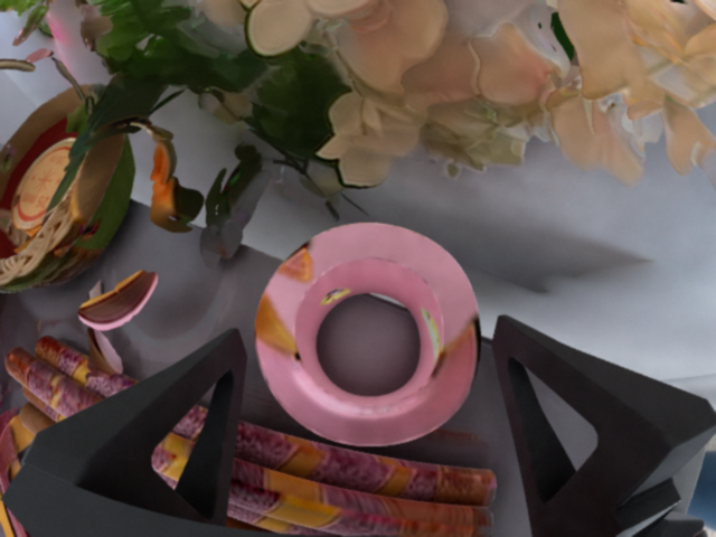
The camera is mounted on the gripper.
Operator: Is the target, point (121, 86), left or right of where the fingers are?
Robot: left
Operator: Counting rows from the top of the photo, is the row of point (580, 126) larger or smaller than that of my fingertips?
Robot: Smaller.
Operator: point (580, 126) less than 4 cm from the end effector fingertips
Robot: No.
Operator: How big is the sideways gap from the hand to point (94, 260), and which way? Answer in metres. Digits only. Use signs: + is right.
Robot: -0.158
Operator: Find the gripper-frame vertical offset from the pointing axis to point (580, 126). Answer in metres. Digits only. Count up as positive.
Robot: 0.072
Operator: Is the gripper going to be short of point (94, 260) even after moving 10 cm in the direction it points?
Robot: No.
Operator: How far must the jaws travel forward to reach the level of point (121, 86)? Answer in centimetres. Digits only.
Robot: 7.6
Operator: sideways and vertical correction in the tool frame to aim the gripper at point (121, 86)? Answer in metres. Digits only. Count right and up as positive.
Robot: -0.125, 0.092
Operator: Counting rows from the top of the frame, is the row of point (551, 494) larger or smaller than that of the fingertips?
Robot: Larger.
